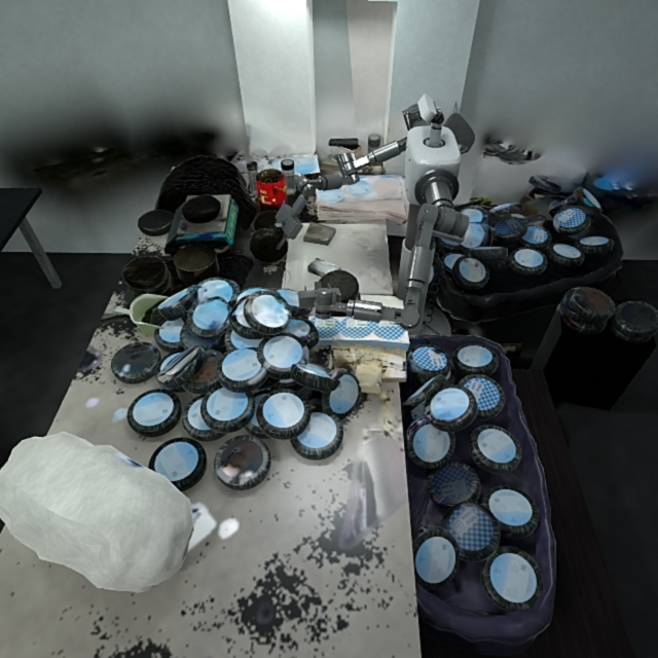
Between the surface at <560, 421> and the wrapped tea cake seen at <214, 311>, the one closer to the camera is the wrapped tea cake seen at <214, 311>.
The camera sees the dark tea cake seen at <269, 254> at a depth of 248 centimetres.
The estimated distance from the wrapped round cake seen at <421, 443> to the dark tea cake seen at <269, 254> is 118 centimetres.
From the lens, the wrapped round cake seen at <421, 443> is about 194 centimetres away.
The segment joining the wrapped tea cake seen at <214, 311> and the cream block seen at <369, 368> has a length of 68 centimetres.
